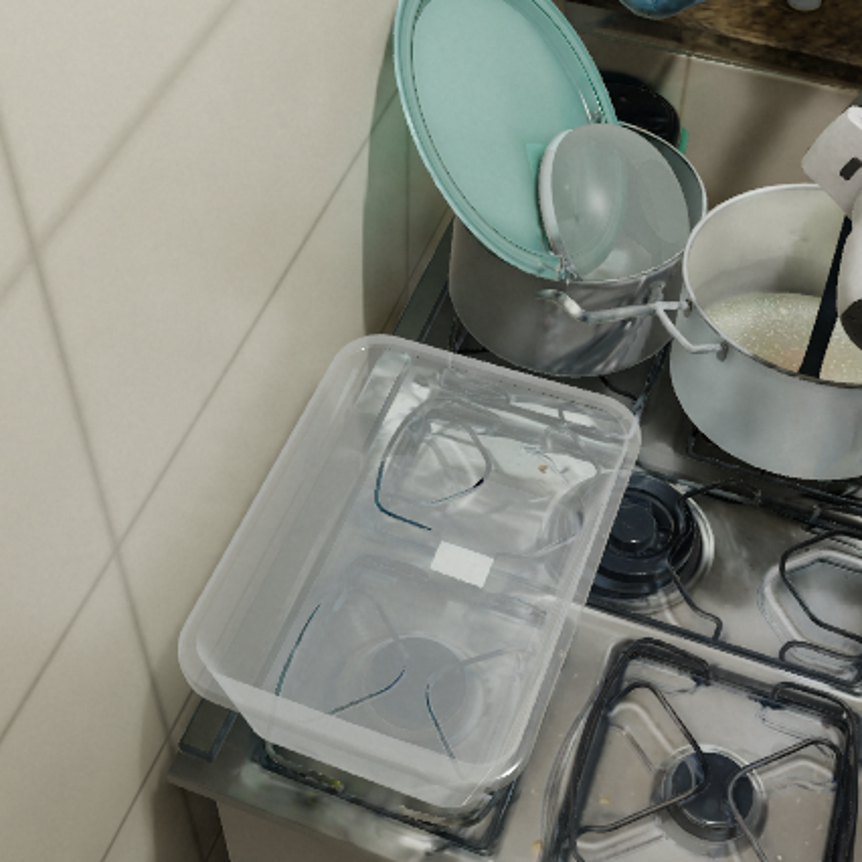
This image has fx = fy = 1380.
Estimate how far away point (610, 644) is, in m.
1.28
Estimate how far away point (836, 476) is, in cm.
132.7
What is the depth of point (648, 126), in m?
2.01
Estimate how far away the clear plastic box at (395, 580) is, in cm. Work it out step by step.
Real span ≈ 38.7 cm
Opposite edges: (330, 764), (475, 360)
Apparent span = √((475 − 330)² + (764 − 360)²) = 429 px
Distance = focal length × real span ÷ apparent span = 1380 × 38.7 ÷ 429 = 124.5 cm
